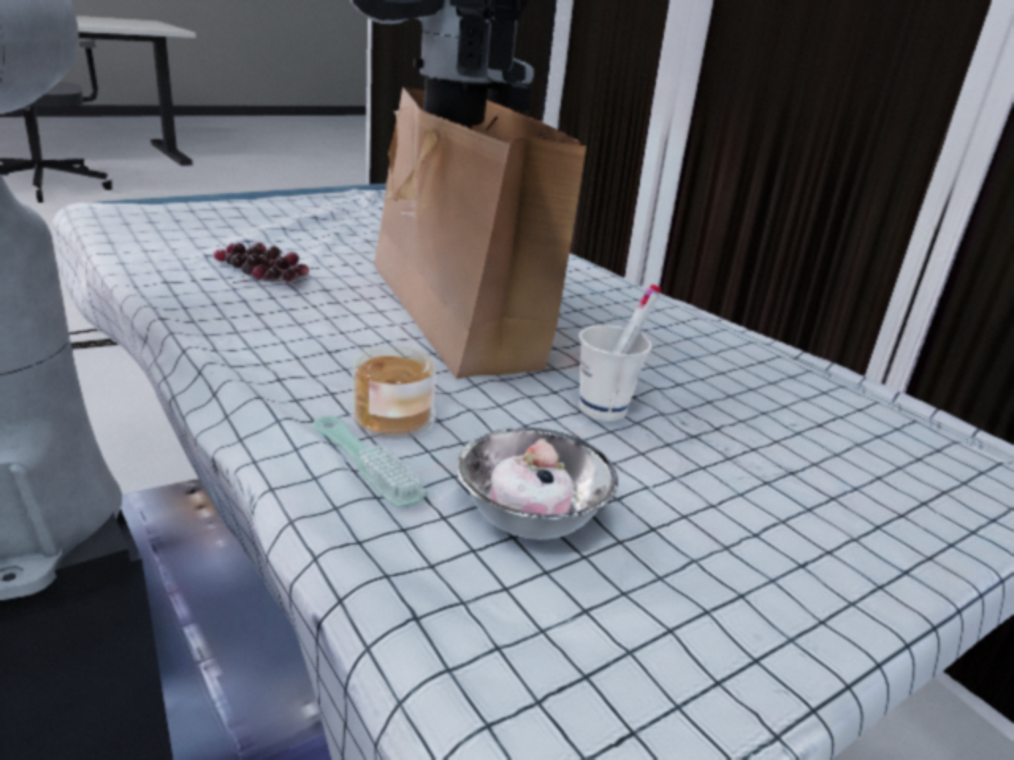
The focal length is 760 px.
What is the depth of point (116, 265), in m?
1.08
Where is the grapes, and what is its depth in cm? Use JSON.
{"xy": [257, 269], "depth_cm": 107.6}
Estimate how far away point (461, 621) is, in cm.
52.9
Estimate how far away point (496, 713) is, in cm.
46.9
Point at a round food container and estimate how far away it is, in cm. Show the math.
Position in the image: (379, 402)
Opposite edges: (351, 387), (433, 387)
Apparent size = 433 - 351 = 82 px
True size: about 7.9 cm
Depth = focal length * true size / apparent size = 760 * 7.9 / 82 = 73.2 cm
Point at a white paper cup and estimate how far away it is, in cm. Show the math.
Position in the image: (606, 396)
Opposite edges: (615, 326), (615, 420)
Apparent size = 420 - 326 = 94 px
True size: about 10.4 cm
Depth = focal length * true size / apparent size = 760 * 10.4 / 94 = 84.1 cm
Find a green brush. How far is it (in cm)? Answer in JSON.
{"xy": [382, 466], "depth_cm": 66.7}
